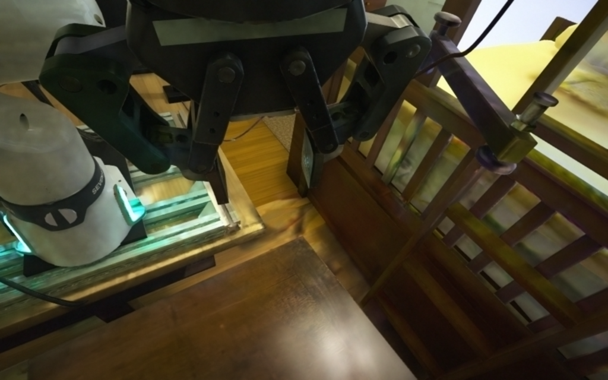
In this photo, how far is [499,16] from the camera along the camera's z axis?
217 mm

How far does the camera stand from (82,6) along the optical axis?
0.929 feet

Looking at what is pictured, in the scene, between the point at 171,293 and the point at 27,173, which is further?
the point at 171,293

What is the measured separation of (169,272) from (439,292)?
81.0cm

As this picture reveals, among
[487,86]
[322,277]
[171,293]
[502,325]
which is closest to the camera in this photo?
[487,86]

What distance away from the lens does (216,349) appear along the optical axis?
0.42 metres

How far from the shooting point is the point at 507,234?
74.6 centimetres

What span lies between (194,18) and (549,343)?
90.8 cm

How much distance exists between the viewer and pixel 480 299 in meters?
0.87

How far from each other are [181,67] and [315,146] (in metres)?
0.08

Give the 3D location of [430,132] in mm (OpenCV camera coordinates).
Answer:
(397, -182, 890)

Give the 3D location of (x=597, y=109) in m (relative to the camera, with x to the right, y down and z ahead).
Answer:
(1.206, -0.331, 1.169)

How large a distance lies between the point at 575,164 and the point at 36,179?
4.057 ft

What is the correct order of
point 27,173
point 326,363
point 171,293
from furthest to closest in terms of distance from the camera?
point 171,293 → point 326,363 → point 27,173

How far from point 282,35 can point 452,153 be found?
875 millimetres

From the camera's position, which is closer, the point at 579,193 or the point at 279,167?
the point at 579,193

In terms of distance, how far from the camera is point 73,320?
0.51 meters

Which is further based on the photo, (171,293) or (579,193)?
(171,293)

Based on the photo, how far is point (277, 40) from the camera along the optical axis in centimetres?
9.9

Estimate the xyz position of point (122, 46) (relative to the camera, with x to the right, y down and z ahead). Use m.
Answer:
(-0.060, -0.048, 0.094)

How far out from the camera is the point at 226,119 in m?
0.12

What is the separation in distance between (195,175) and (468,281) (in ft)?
3.19

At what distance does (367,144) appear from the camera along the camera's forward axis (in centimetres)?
115.0
